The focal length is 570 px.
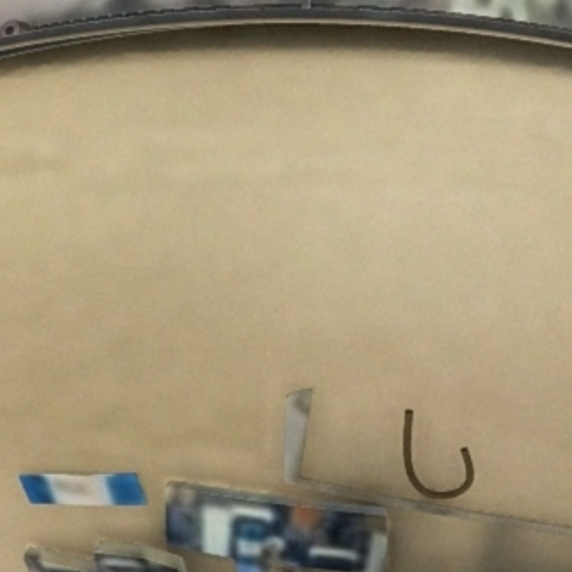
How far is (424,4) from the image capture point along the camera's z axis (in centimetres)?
10.5

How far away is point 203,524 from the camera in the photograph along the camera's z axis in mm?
152

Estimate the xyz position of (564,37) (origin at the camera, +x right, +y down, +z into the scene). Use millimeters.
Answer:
(52, -49, 95)

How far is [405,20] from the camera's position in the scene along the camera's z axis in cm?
9.7

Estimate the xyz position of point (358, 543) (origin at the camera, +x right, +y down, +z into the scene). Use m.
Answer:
(0.020, 0.072, 0.149)

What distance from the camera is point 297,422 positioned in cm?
14.1

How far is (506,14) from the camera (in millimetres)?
104

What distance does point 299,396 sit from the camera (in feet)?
0.457

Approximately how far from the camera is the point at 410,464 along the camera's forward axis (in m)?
0.142

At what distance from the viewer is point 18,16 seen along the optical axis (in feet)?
0.368
